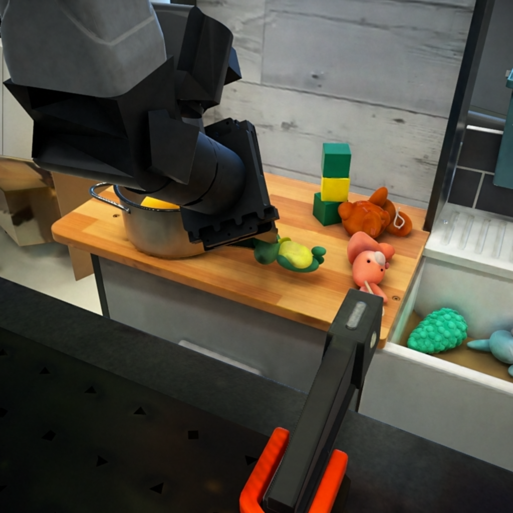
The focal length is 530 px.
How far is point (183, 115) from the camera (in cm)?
38.0
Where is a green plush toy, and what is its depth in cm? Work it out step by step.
Pixel: (301, 259)
Opposite edges: (254, 245), (324, 261)
Size in the image = sqrt((324 - 254)^2 + (261 - 245)^2) = 72 px
True size ≈ 7.0 cm
Distance from the camera = focal length * true size / size in the image = 530 * 7.0 / 72 = 51.5 cm
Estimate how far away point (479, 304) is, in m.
0.596
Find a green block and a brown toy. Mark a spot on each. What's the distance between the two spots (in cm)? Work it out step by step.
Green block: at (333, 164), depth ≈ 58.0 cm
Brown toy: at (367, 221), depth ≈ 57.0 cm
Gap in the image plane ≈ 7.2 cm
Depth gap = 58.0 - 57.0 = 1.0 cm
Straight-line distance = sqrt(gap in the image plane^2 + depth gap^2) = sqrt(7.2^2 + 1.0^2) = 7.3 cm
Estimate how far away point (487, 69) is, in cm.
117.6
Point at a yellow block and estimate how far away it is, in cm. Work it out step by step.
Pixel: (338, 185)
Opposite edges: (320, 188), (349, 188)
Size in the image = 349 - 320 = 29 px
True size ≈ 3.3 cm
Distance from the camera = focal length * true size / size in the image = 530 * 3.3 / 29 = 60.3 cm
